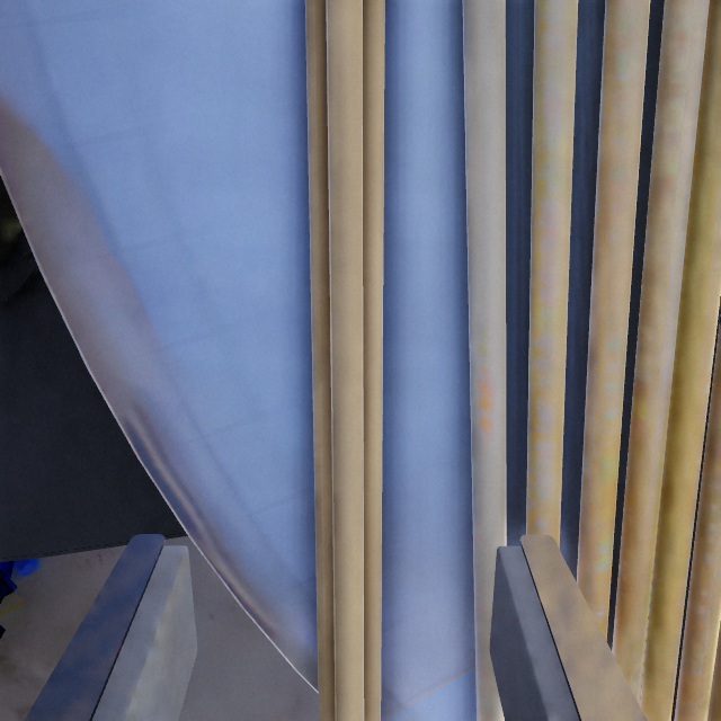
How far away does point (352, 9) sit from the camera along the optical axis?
0.166 m

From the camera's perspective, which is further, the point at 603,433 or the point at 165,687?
the point at 603,433

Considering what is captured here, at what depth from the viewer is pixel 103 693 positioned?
7.6cm

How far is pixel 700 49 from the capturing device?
17.3 centimetres

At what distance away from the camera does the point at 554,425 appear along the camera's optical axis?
20.5cm

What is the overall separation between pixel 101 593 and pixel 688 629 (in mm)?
199

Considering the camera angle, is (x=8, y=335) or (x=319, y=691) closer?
(x=319, y=691)

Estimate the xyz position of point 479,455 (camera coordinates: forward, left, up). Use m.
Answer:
(0.209, -0.032, -0.026)

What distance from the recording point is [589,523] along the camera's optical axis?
216 mm

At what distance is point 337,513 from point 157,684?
0.417 ft

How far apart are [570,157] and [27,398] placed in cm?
46.4

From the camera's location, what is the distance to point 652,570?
0.731ft

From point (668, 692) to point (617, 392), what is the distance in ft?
0.339

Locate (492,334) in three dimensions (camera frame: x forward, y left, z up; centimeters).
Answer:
(19.6, -3.4, 0.7)

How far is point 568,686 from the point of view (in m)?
0.076

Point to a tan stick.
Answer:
[615,237]

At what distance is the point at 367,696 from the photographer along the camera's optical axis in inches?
9.41

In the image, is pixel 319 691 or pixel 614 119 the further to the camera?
pixel 319 691
